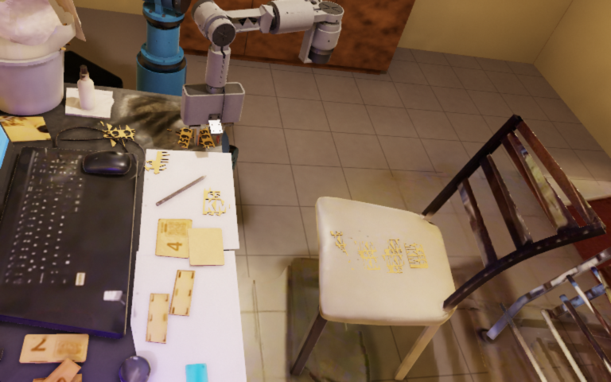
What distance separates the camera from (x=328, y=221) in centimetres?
160.0

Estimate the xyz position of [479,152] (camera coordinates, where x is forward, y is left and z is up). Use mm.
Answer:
(1504, -515, 114)

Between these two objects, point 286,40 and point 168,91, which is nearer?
point 168,91

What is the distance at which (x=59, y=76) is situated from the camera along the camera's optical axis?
118.6 centimetres

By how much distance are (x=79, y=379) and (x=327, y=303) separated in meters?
0.72

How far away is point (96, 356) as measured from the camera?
2.780 ft

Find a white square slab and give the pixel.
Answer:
[71, 103]

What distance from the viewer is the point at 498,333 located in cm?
196.1

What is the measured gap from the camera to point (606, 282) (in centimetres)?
158.2

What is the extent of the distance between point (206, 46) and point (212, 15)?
1.88 meters

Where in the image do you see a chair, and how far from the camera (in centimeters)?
(407, 302), 145.0 centimeters

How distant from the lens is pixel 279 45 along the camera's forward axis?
2901 millimetres

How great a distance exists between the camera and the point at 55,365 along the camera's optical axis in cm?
82.3

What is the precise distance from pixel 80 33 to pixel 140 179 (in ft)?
1.15

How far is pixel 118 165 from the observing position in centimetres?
108.5

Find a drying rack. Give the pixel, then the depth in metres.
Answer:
(596, 290), 1.739 metres

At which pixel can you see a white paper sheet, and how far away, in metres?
(215, 340), 0.913 metres

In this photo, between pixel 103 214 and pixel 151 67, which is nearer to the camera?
pixel 103 214

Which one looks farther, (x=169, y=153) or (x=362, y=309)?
(x=362, y=309)

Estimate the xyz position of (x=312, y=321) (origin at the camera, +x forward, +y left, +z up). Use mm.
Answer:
(1509, -20, -387)

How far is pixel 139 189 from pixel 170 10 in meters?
0.70

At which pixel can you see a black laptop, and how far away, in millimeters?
(66, 214), 1004 millimeters
